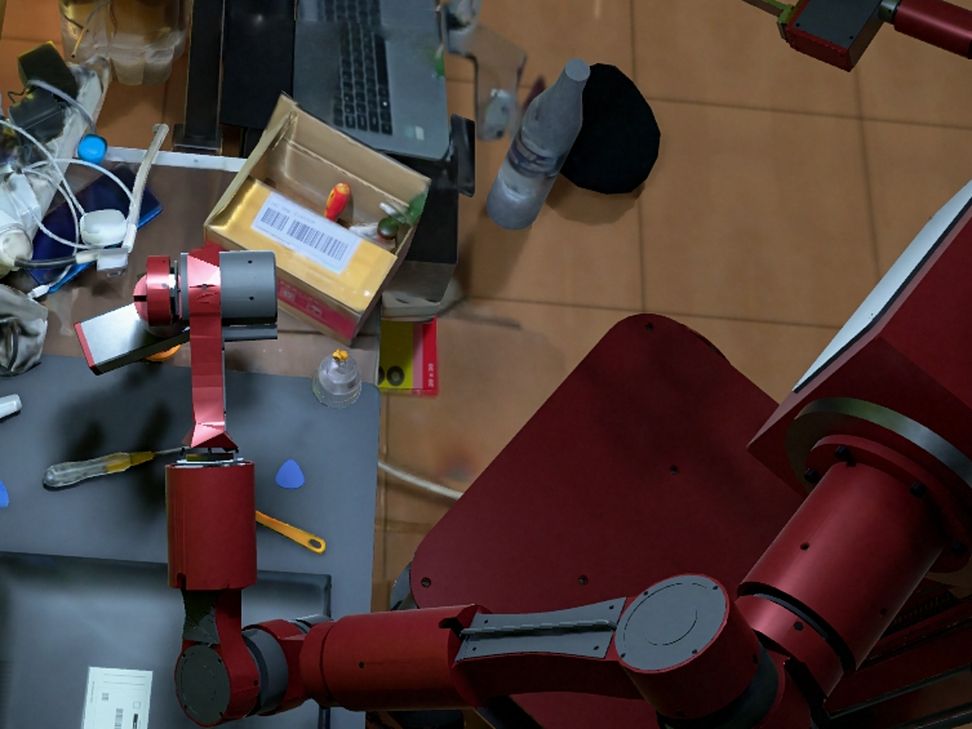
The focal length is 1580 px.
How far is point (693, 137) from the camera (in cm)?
265.4
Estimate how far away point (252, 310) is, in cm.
124.3
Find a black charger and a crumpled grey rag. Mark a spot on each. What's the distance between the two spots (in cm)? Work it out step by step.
Black charger: pixel (41, 127), depth ≈ 165.9 cm
Crumpled grey rag: pixel (0, 336), depth ≈ 159.9 cm
Gap across the image ≈ 21.8 cm
Depth gap = 165.9 - 159.9 = 6.0 cm
Distance = √(gap across the image² + depth gap²) = √(21.8² + 6.0²) = 22.6 cm
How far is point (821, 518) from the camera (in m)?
1.09
